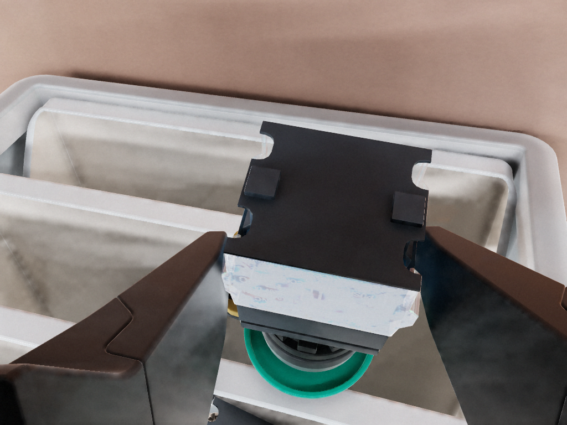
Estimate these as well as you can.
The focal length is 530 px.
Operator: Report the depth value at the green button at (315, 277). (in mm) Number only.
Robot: 88
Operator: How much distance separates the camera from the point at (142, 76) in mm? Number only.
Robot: 302
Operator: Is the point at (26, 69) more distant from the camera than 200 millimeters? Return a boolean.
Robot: True
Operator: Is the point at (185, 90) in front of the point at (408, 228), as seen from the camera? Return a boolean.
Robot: False
